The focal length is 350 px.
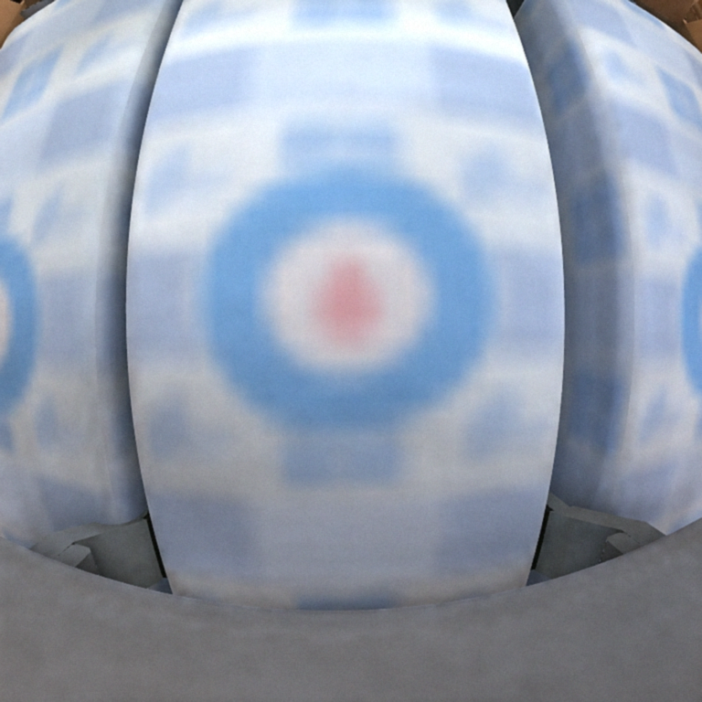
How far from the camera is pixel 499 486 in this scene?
0.06 metres

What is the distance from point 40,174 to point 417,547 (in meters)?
0.12

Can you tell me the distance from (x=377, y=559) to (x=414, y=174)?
0.236 ft

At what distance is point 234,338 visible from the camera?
0.06 metres

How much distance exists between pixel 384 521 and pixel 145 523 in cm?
5.4

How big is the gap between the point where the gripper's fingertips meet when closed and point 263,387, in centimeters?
5.1

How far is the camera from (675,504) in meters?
0.06

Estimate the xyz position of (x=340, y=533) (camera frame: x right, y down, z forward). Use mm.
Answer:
(-2, 34, 60)

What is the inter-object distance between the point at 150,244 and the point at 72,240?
0.79 inches

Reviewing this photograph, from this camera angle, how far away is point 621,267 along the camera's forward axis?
0.06 metres

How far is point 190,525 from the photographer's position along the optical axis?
0.06 metres

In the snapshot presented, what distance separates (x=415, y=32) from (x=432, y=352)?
68 mm

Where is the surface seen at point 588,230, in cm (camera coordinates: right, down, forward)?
(6.0, -3.1, 7.2)

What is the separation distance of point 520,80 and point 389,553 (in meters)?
0.10

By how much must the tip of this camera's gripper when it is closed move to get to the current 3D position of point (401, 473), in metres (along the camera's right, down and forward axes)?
(0.010, -0.024, -0.027)

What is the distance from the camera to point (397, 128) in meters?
0.06

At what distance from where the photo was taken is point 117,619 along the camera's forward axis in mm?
26

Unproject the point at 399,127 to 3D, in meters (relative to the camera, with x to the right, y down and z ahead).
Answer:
(0.009, -0.040, 0.055)

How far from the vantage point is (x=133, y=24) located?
0.160 ft

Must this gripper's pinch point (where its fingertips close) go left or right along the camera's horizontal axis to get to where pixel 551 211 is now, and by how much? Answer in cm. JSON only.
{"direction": "right", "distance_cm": 3.9}

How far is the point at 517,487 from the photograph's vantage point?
60 mm
